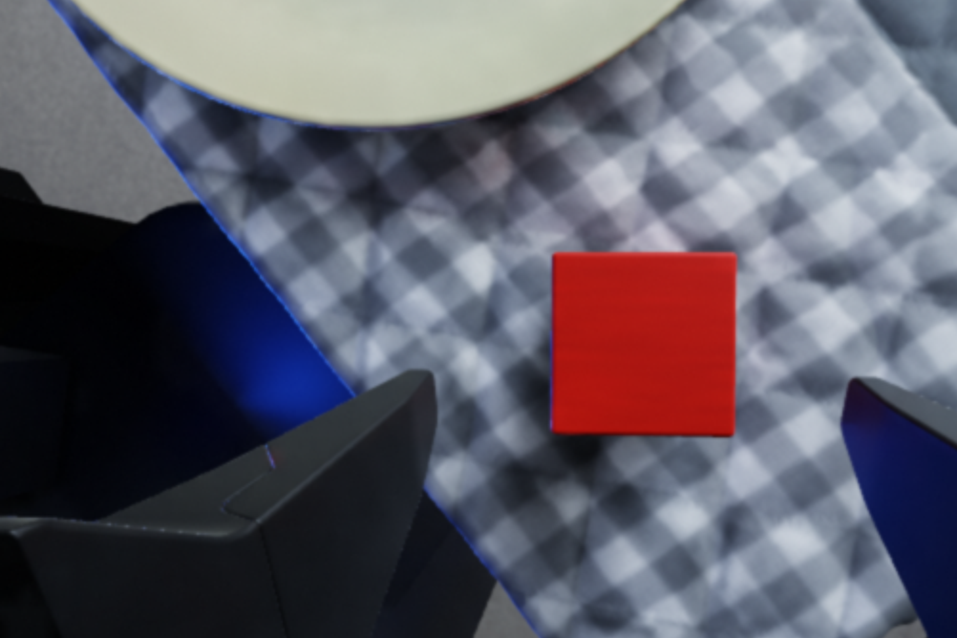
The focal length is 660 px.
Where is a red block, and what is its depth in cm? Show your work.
Pixel: (606, 306)
Edges: (552, 343), (735, 345)
Size in pixels = sqrt((735 - 552)^2 + (345 - 343)^2) = 183 px
True size: about 3.1 cm
Depth = focal length * true size / size in pixels = 660 * 3.1 / 183 = 11.2 cm
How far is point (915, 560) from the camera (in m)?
0.090
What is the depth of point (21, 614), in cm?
4.1
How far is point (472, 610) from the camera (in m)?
0.496
